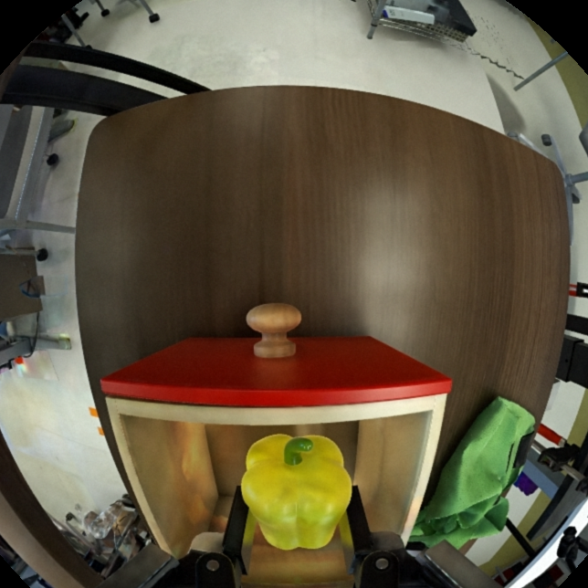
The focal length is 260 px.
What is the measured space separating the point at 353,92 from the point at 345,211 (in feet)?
0.310

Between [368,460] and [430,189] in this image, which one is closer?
[368,460]

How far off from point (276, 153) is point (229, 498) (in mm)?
241

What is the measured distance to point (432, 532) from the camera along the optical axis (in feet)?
0.558

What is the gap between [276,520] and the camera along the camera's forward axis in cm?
7.0

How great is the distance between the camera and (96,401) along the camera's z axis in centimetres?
15.9

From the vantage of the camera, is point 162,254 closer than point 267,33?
Yes

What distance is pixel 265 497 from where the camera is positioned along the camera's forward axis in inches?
2.92

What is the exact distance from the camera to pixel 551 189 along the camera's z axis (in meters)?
0.152

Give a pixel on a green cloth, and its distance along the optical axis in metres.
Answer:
(488, 470), 0.165 metres

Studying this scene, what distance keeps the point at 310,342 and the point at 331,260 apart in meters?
0.051

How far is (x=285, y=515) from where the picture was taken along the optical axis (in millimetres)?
71

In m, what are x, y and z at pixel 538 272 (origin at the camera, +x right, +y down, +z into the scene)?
(0.214, -0.025, 0.159)

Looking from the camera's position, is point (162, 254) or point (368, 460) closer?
point (368, 460)

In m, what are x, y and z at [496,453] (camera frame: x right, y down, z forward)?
(0.199, 0.150, 0.165)

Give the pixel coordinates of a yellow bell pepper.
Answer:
(306, 488)

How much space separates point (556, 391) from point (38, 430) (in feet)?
9.420

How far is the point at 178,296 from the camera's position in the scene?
0.154 meters

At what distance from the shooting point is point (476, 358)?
0.163 meters
